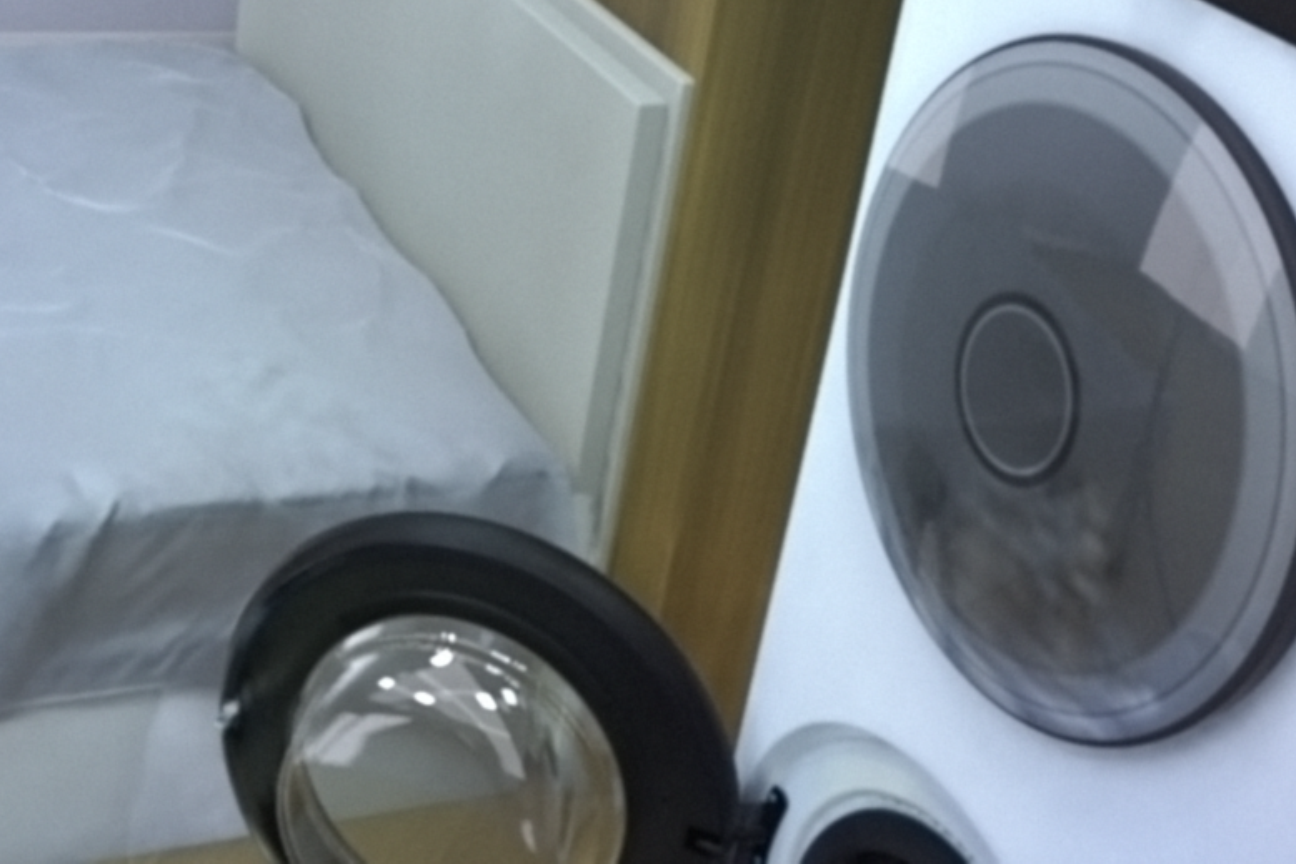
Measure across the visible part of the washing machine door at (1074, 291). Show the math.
Actual span ~ 44.3 cm
Edge pixels: (1024, 36), (1164, 739)
Apparent span = sqrt((1164 - 1024)**2 + (739 - 36)**2) = 717 px
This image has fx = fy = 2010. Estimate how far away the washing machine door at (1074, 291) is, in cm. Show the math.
Depth = focal length * actual span / apparent span = 2010 * 44.3 / 717 = 124.2 cm
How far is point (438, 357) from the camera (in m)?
2.512
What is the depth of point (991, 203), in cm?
130.7
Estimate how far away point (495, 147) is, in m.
2.470
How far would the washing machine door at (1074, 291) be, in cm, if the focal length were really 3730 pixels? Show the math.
Depth = focal length * actual span / apparent span = 3730 * 44.3 / 717 = 230.5 cm
